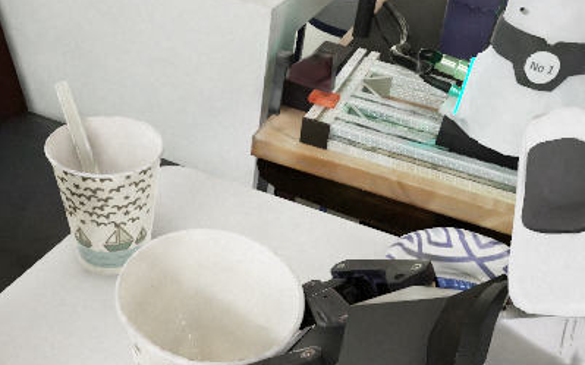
I want to know how far the cream plastic knife near <85, 156> is from the paper cup near <128, 191>. Round it. Reply in plain English.
roughly 7 cm
Distance, the thick black cord near <431, 57> to the point at <584, 197>? Round it. Reply in plain English.
They're about 66 cm apart.
What's the depth to the paper cup near <128, 191>? Round it. Reply in plain English.
Looks like 43 cm.
How far do you reckon the point at <37, 305> is from the point at <453, 301>? Round it. Reply in plain English.
38 cm or so.
Hey, which is nearer the camera, the cream plastic knife near <85, 156> or the thick black cord near <431, 57>? Reply in plain English.
That's the cream plastic knife.
